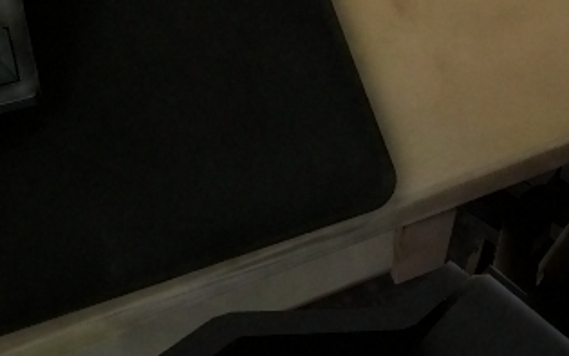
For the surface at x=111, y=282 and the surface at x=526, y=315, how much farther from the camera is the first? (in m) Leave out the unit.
0.210
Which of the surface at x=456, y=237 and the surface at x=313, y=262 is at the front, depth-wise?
surface at x=313, y=262
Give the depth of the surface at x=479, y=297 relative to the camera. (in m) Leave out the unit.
0.247
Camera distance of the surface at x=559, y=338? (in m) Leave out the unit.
0.249
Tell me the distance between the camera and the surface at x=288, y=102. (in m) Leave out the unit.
0.477
